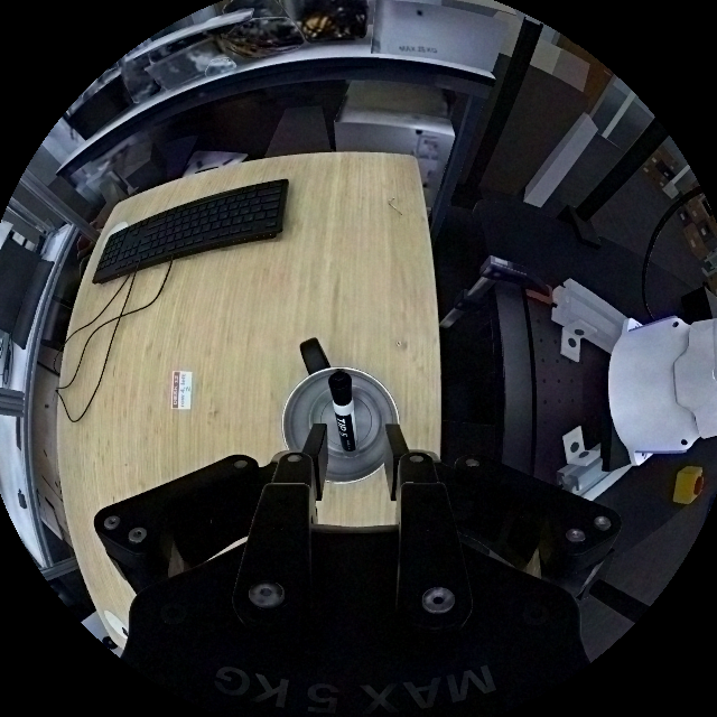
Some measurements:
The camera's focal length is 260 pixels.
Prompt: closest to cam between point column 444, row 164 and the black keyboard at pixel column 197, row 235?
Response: Should be the black keyboard at pixel column 197, row 235.

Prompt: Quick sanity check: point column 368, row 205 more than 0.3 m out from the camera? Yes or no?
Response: yes

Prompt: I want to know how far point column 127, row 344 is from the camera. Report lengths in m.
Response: Maybe 0.322 m.

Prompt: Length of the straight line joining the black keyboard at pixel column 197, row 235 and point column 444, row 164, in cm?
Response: Looks like 70.4 cm.

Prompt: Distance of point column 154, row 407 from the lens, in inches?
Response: That's 11.9 in.

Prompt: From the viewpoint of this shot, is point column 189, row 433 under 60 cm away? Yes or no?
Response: yes

